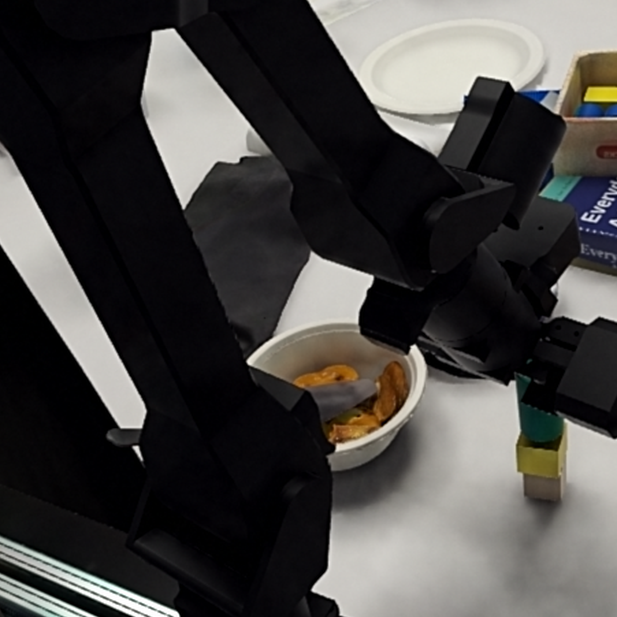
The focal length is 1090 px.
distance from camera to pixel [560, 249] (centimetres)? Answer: roughly 64.4 centimetres
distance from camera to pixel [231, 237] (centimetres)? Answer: roughly 109.8 centimetres
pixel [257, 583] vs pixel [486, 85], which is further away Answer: pixel [486, 85]
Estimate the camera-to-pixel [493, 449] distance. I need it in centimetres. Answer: roughly 84.2 centimetres
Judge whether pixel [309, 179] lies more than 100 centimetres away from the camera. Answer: no
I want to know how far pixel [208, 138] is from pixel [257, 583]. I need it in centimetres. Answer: roughly 89.4 centimetres
